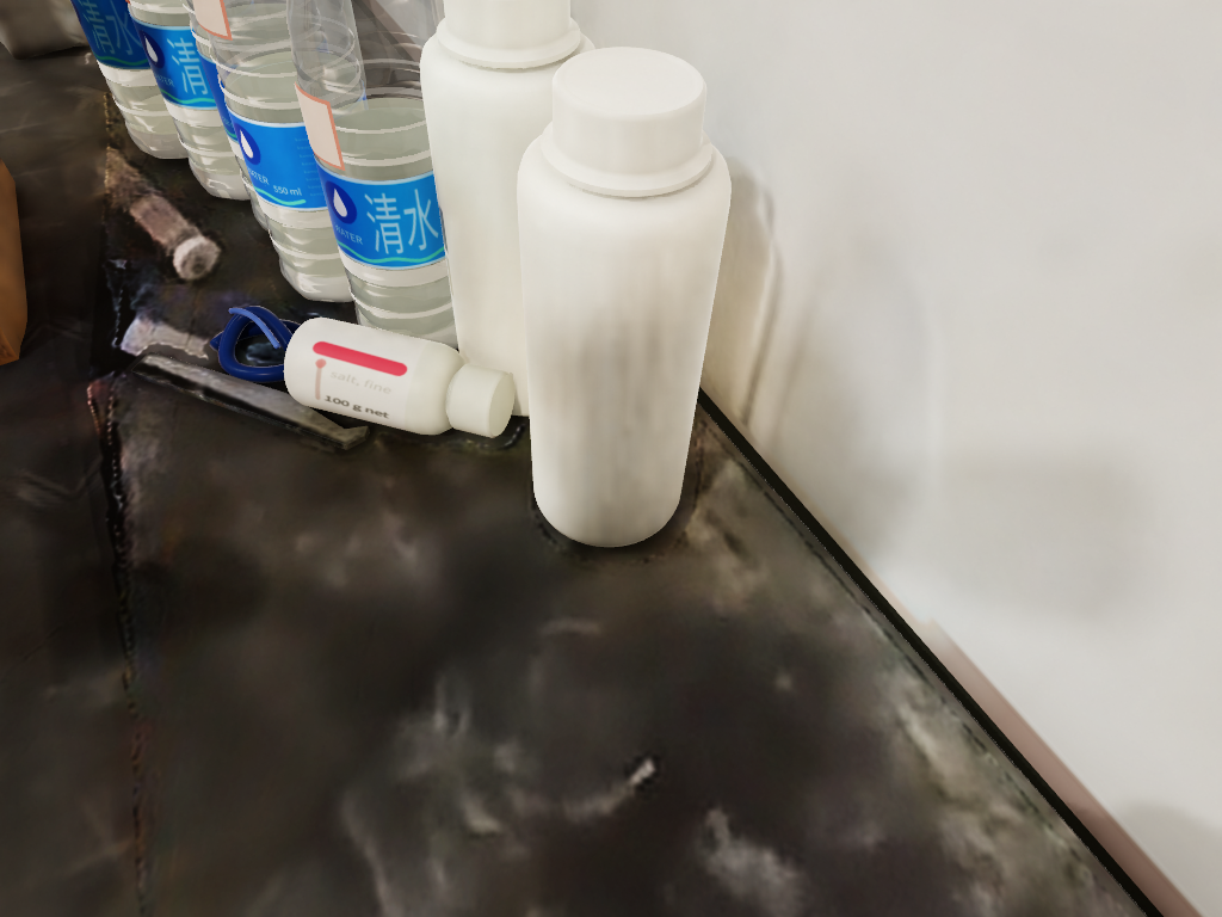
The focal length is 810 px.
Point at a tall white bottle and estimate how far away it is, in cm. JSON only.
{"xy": [621, 182], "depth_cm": 22.4}
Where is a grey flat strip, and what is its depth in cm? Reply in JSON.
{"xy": [307, 419], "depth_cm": 38.5}
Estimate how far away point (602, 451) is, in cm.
29.8
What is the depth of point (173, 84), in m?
0.447
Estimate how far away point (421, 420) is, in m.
0.362
